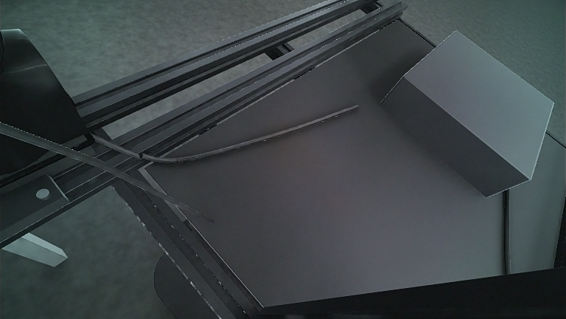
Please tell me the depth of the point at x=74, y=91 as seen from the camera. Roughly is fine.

112 cm.

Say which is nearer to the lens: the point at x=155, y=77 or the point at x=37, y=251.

The point at x=155, y=77.

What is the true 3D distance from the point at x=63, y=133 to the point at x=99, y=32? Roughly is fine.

144 cm.

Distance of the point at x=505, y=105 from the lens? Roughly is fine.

45 cm.

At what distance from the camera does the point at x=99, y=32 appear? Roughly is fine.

131 cm.

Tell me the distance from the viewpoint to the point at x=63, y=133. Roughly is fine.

23 cm.

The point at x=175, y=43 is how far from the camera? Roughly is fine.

142 cm.

